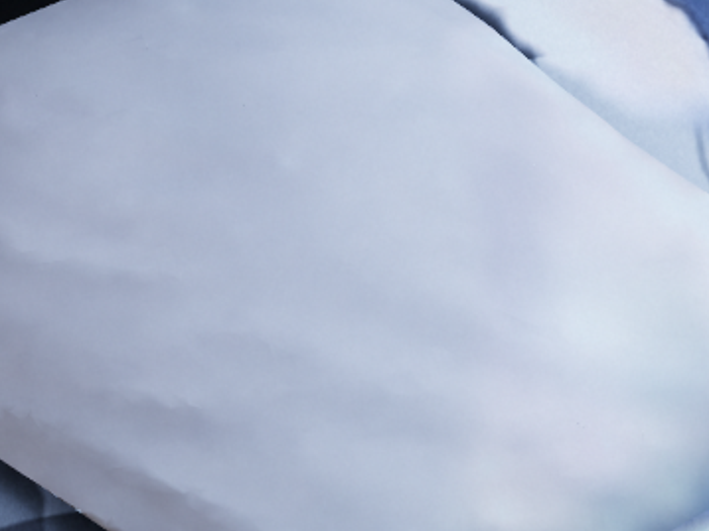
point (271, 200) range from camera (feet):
4.8
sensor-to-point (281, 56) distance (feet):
4.9
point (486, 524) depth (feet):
4.7
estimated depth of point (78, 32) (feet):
5.0
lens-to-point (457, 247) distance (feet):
4.8
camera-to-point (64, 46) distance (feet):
5.0
